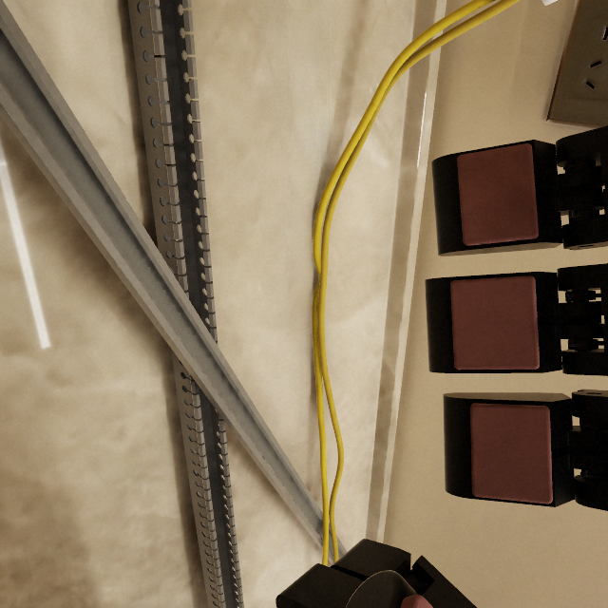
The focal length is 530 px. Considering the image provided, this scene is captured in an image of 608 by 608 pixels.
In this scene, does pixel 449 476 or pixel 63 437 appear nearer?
pixel 449 476

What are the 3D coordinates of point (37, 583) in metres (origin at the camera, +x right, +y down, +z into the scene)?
(-0.176, 0.185, 0.350)

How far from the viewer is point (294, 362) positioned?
48.2 cm

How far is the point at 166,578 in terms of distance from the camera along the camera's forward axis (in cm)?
44.7

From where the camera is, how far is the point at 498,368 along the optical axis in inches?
5.33

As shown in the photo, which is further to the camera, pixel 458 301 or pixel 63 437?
pixel 63 437

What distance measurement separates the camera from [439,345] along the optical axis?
144 mm

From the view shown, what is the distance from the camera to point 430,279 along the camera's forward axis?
0.478 feet

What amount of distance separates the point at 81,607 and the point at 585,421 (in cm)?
39.2

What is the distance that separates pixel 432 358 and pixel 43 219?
22.4 cm

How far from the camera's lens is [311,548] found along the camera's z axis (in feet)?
2.06

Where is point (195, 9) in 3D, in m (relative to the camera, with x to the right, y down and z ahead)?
(-0.062, -0.168, 0.301)

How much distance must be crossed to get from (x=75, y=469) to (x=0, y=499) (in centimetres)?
4.5

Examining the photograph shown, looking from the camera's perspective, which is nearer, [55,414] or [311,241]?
[55,414]

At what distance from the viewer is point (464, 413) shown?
13.9 centimetres

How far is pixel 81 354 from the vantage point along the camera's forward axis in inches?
12.55

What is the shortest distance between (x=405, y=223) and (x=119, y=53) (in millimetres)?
318
